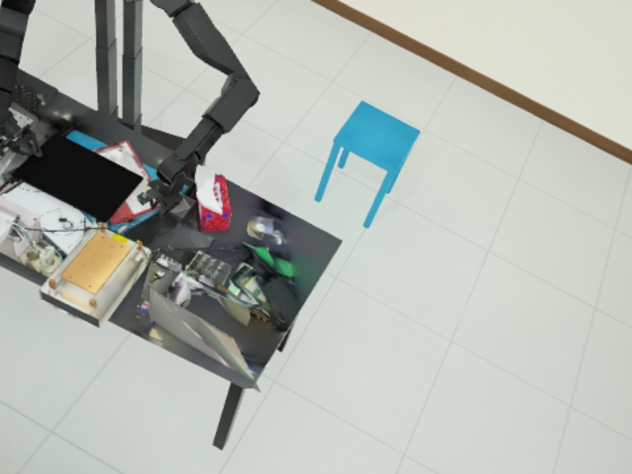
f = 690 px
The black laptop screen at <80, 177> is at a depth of 2.26 meters.
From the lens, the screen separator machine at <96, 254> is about 2.02 meters away.
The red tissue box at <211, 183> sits 2.28 meters from the camera.
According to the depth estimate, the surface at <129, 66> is 2.41 meters from the camera.
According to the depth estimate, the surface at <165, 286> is 2.05 meters from the camera.
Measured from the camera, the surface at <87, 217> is 2.21 meters away.
